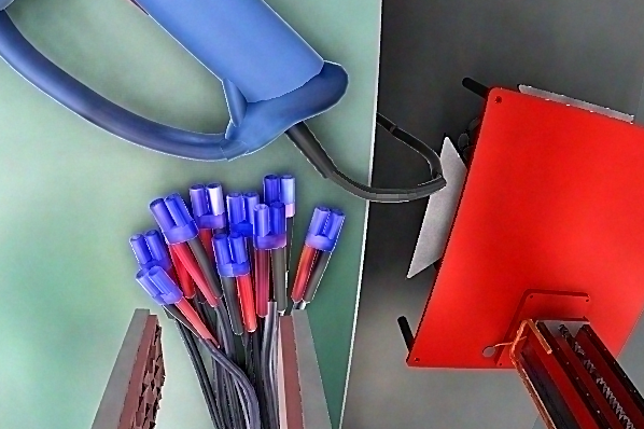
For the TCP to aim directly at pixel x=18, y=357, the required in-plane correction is 6 inches left and 6 inches down.
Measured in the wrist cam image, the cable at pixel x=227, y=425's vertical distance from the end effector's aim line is 8 inches down.
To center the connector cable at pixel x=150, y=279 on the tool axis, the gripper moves 2 inches left and 3 inches down.
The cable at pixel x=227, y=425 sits 14 inches from the camera.
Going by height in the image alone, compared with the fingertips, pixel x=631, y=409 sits lower.
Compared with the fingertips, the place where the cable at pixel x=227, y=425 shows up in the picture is lower.
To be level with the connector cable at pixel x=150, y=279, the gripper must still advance 6 inches.
